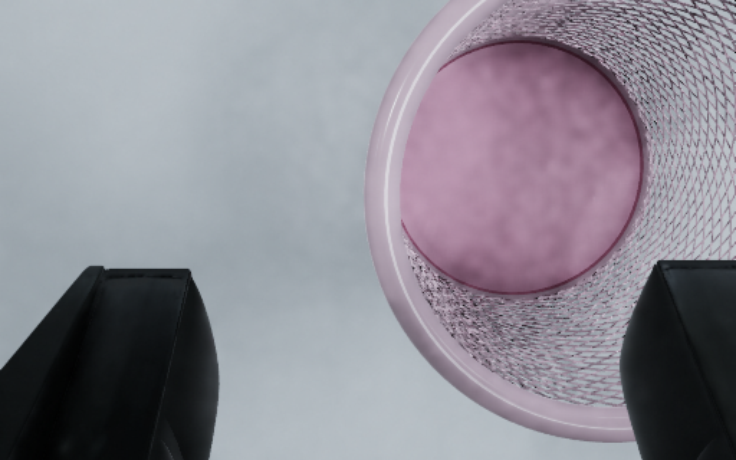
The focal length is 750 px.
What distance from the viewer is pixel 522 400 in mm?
130

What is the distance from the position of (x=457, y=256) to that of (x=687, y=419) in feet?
0.490

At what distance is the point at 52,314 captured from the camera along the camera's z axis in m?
0.076

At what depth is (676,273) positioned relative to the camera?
0.083 meters

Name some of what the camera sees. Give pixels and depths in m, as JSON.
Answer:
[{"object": "pink pen holder", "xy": [503, 209], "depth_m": 0.220}]

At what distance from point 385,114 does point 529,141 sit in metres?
0.104

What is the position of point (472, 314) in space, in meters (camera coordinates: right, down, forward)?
(0.026, 0.021, 0.187)

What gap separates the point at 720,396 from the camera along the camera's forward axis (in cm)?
7.1

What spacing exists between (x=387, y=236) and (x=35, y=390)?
69 millimetres

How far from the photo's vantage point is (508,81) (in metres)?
0.215

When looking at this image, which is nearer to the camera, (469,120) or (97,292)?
(97,292)

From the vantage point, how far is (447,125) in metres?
0.217

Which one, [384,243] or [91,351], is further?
[384,243]

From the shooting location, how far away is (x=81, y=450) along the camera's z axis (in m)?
0.067

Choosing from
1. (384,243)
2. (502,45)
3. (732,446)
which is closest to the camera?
(732,446)

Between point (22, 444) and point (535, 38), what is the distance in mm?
182

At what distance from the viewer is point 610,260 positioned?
0.218 m

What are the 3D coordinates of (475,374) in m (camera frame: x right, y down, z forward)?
(0.018, 0.025, 0.129)
